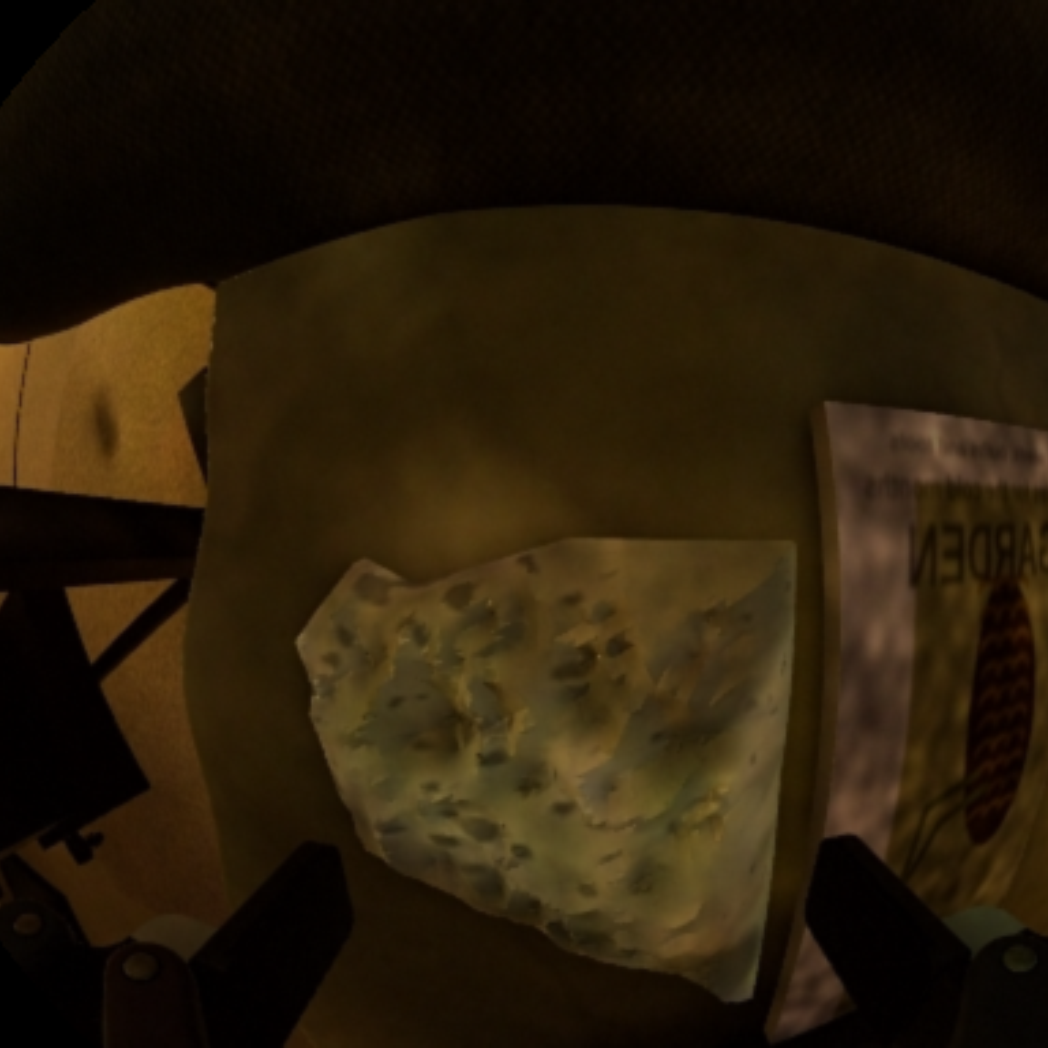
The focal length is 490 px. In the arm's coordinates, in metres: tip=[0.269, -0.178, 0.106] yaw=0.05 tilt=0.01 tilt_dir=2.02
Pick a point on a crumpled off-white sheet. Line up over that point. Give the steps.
Crumpled off-white sheet: pixel (593, 779)
Going straight down, the gripper lands at: (579, 836)
Offset right in the picture ≈ 0.003 m
Offset up in the picture ≈ 0.014 m
Picture right, in the arm's axes = (cos(yaw), sin(yaw)) = (cos(0.05), sin(0.05)) = (0.999, 0.050)
Picture up, in the arm's axes = (-sin(yaw), cos(yaw)) = (-0.050, 0.999)
Move = offset right * picture right + offset up * picture up = 0.003 * (0.999, 0.050) + 0.014 * (-0.050, 0.999) = (0.002, 0.014) m
New position = tip + move = (0.269, -0.178) + (0.002, 0.014) = (0.271, -0.164) m
Distance to move = sqrt(0.002^2 + 0.014^2) = 0.014 m
Lined up to begin with (within 0.02 m)? 0.014 < 0.02, so yes
